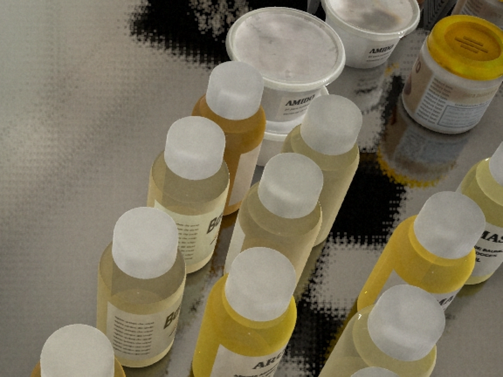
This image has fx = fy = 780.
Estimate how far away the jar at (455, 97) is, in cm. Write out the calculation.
Actual span ~ 5.5 cm
Edge pixels: (409, 73), (483, 112)
Span in the image = sqrt((483 - 409)**2 + (112 - 73)**2) = 84 px
Depth = focal length * actual span / span in the image = 780 * 5.5 / 84 = 51.1 cm
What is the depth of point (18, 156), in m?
0.493
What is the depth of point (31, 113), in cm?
51.6
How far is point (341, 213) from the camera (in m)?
0.487
